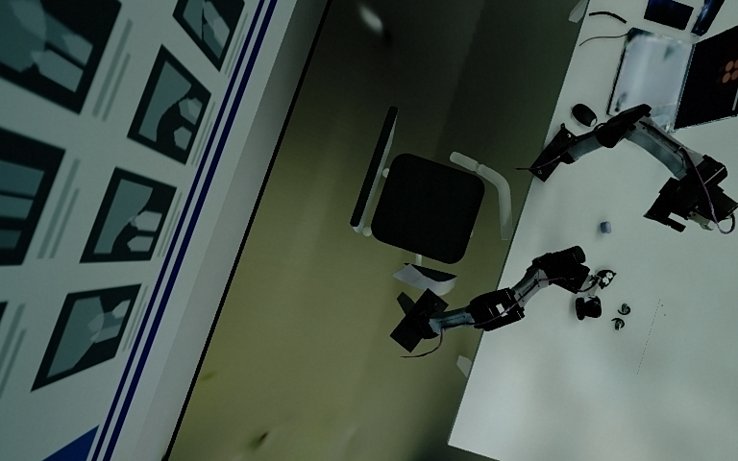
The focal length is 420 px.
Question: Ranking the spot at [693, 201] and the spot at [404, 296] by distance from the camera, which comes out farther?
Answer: spot at [404, 296]

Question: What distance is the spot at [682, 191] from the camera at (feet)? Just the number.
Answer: 3.6

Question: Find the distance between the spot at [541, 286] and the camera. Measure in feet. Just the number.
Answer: 4.1

